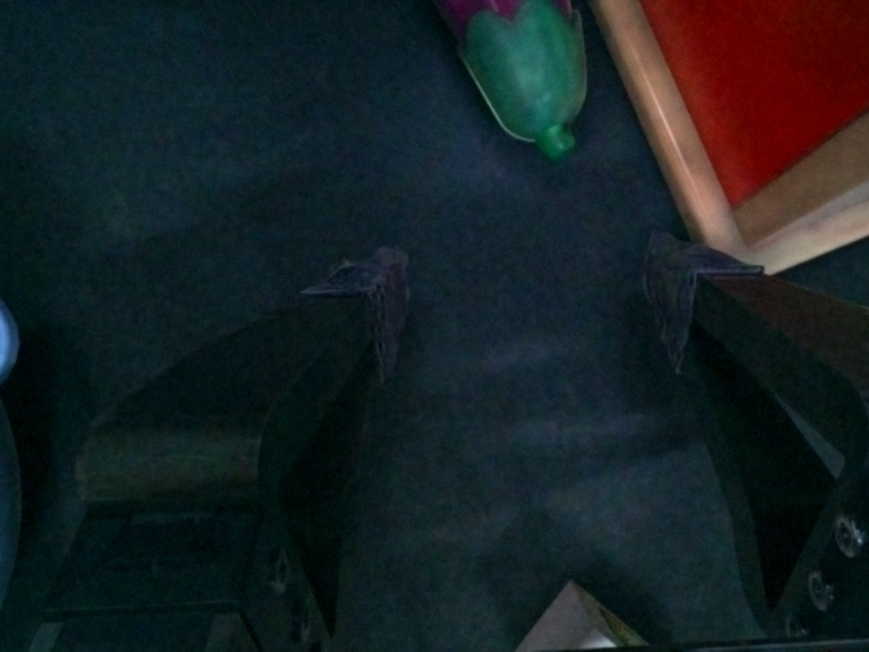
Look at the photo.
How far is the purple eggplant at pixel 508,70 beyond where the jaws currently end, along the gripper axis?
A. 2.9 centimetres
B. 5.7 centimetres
A
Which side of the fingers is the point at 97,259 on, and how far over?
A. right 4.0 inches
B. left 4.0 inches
B
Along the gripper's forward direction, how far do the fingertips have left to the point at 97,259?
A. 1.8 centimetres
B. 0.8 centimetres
A
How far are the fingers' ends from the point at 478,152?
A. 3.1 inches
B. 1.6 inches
B
